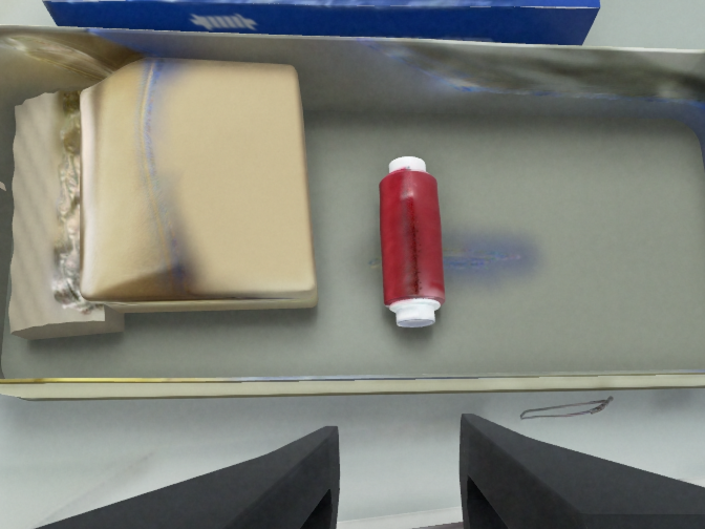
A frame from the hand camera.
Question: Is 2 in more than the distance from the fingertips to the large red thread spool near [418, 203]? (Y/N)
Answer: N

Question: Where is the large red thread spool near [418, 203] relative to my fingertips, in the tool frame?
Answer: 0.2 in right, then 1.5 in up, then 3.7 in forward

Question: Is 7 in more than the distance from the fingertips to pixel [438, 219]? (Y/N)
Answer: Y

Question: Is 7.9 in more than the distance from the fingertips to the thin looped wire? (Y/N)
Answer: Y

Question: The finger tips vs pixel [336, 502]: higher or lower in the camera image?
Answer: higher

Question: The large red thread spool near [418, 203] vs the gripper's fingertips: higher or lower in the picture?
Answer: higher

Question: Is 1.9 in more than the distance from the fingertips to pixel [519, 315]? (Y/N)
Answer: N

